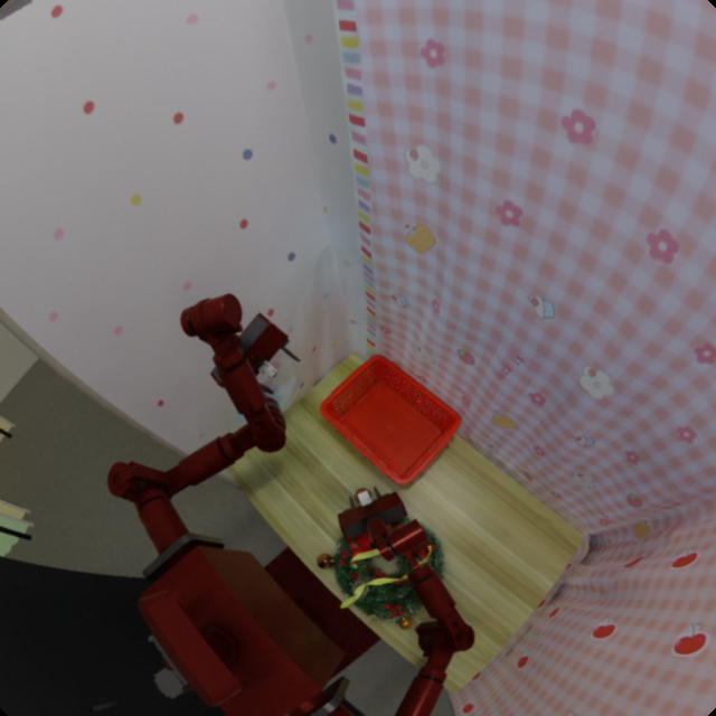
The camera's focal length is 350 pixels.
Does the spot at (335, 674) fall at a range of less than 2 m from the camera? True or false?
True.

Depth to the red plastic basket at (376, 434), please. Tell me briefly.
Roughly 1.059 m from the viewpoint.

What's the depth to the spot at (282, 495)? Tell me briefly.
I'd say 0.984 m.

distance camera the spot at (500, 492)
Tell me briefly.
Roughly 0.911 m from the viewpoint.

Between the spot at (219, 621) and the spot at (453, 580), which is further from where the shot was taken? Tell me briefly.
Looks like the spot at (453, 580).

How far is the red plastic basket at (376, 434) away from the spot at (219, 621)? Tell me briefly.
~0.738 m

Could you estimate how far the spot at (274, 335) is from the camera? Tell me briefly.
The depth is 0.679 m.

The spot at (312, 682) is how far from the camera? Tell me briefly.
Close to 0.335 m.

